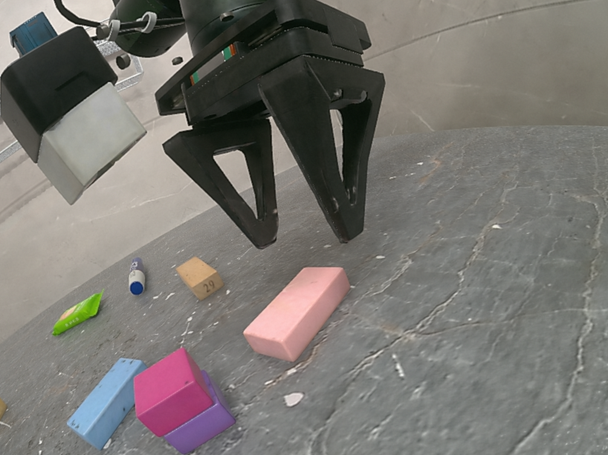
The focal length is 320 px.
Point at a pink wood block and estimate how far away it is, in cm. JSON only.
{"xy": [287, 340], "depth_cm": 14.3}
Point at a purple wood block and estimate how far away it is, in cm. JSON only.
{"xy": [208, 427], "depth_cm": 11.5}
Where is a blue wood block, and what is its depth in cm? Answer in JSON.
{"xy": [94, 423], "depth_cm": 12.2}
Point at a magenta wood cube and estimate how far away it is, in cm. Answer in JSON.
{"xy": [175, 391], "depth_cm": 10.6}
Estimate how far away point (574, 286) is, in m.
0.117
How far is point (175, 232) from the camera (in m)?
0.542
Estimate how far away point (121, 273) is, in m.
0.436
